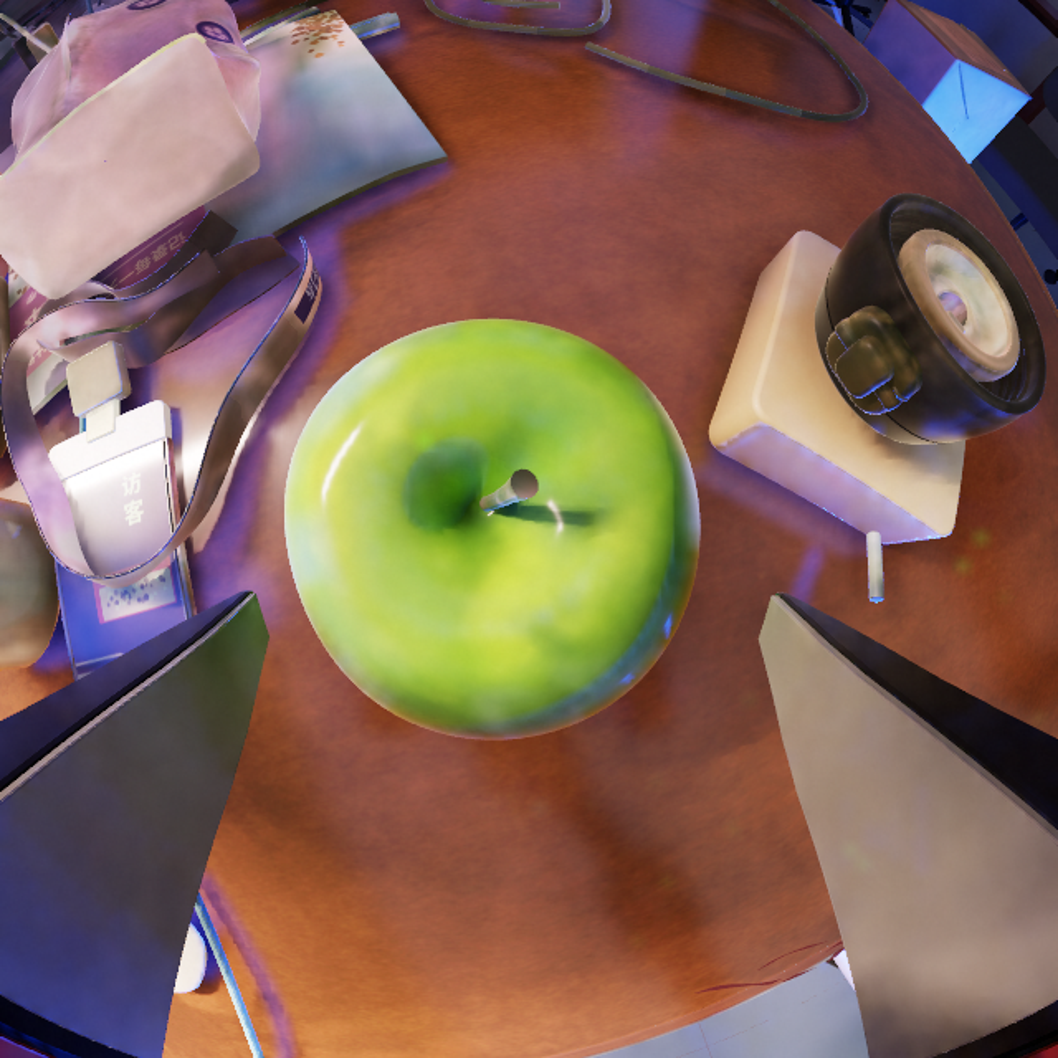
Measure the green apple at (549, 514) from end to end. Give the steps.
Real span ~ 6.6 cm
Opposite edges: (294, 578), (694, 478)
Apparent span = sqrt((694 - 294)**2 + (578 - 478)**2) = 412 px
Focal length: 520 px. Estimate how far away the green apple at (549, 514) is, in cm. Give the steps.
Depth = focal length * real span / apparent span = 520 * 6.6 / 412 = 8.3 cm
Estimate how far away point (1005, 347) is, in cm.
8.4
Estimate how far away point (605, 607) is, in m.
0.074
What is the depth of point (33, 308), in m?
0.141
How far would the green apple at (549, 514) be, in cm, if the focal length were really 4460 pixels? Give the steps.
Depth = focal length * real span / apparent span = 4460 * 6.6 / 412 = 71.4 cm
